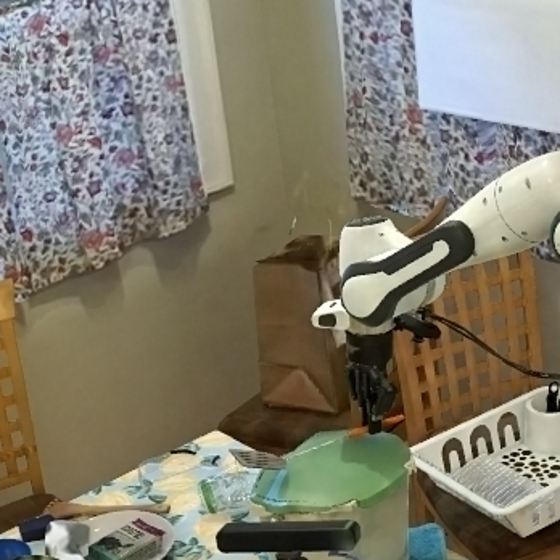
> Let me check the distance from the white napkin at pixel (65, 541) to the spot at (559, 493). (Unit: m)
1.05 meters
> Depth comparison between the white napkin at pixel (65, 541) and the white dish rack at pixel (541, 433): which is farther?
the white dish rack
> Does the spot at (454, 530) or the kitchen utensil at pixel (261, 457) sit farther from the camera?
the spot at (454, 530)
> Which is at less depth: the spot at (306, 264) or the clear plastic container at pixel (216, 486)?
the clear plastic container at pixel (216, 486)
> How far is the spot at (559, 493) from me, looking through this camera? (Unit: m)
3.12 meters
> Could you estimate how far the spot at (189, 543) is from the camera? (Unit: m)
2.70 meters
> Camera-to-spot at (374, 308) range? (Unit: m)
2.20 meters
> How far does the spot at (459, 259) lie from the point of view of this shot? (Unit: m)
2.11 meters
